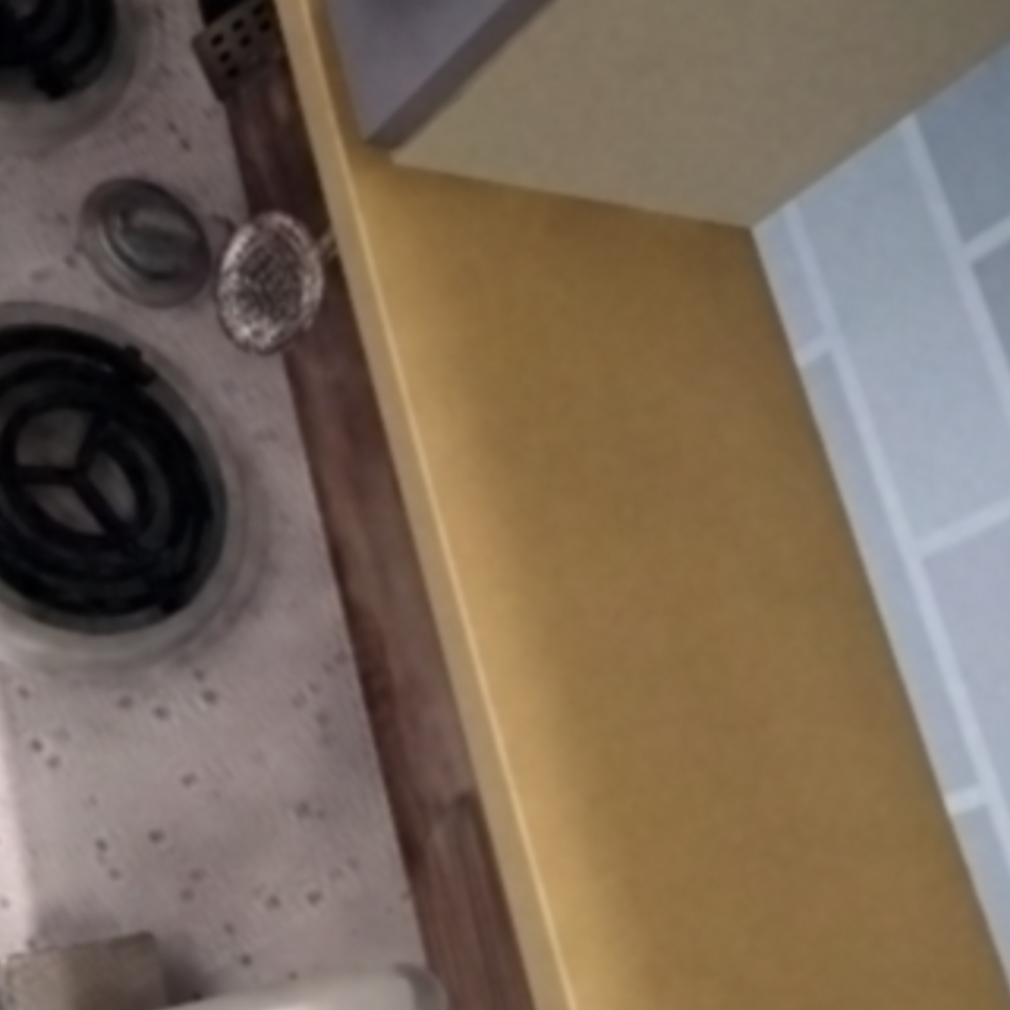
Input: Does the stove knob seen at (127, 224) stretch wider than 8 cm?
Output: Nope
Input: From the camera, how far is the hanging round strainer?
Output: Around 53.3 cm
